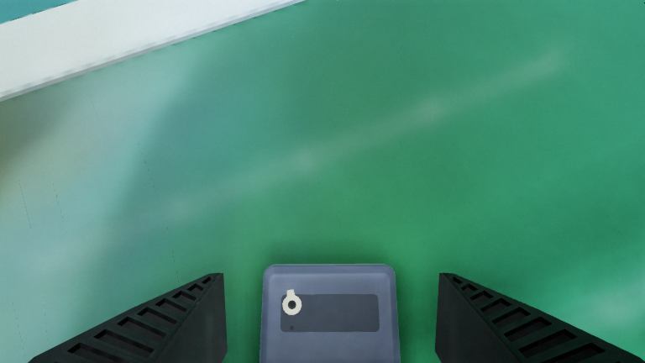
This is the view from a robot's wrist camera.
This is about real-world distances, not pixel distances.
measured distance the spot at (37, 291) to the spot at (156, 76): 9.9cm
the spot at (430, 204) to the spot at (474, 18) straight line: 9.7cm
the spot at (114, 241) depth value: 12.2cm
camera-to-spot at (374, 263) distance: 12.1cm
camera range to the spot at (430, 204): 12.7cm
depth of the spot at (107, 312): 11.6cm
